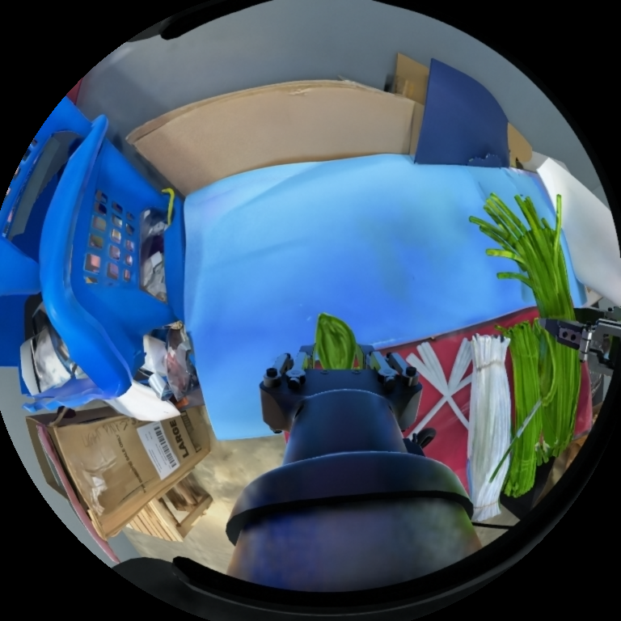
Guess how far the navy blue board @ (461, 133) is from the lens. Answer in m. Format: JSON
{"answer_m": 0.252}
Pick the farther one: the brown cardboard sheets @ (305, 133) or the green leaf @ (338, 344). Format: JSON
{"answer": "brown cardboard sheets"}
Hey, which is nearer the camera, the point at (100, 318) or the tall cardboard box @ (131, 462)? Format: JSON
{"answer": "point at (100, 318)"}
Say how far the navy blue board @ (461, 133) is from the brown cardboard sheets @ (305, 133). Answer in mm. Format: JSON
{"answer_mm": 289}
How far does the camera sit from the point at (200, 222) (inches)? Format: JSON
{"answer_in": 12.4}
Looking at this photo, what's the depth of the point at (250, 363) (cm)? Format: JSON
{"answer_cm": 28.5}
